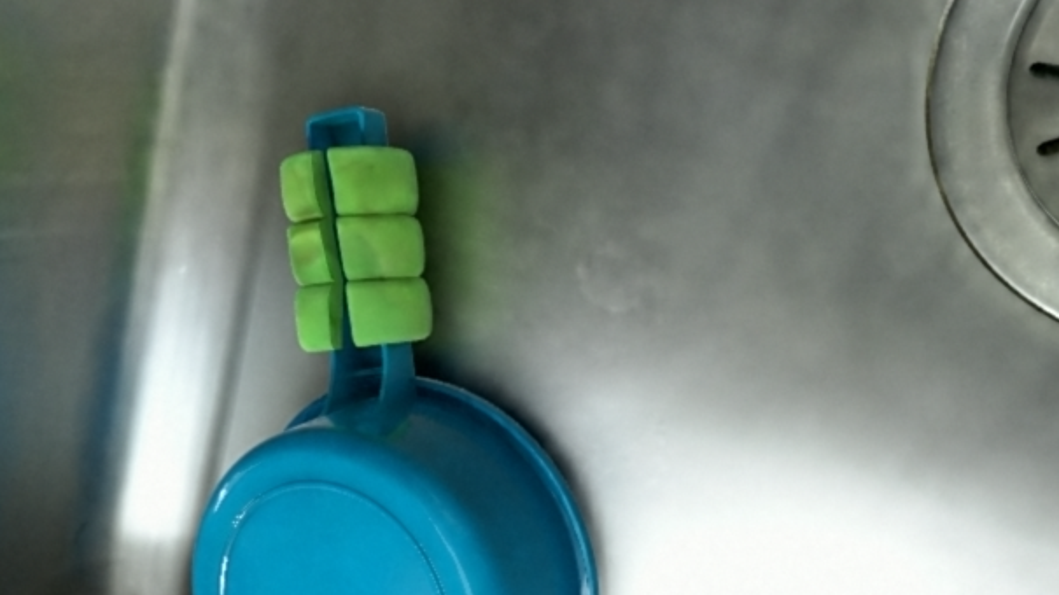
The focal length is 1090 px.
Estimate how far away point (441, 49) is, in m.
0.31
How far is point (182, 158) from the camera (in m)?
0.34
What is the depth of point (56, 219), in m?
0.32
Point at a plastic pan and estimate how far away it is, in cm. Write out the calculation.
Pixel: (336, 559)
Endpoints: (196, 538), (486, 401)
Apparent size = sqrt((486 - 196)^2 + (538 - 401)^2) = 321 px
Real size ≈ 9.0 cm
Depth = focal length * real size / apparent size = 1090 * 9.0 / 321 = 30.6 cm
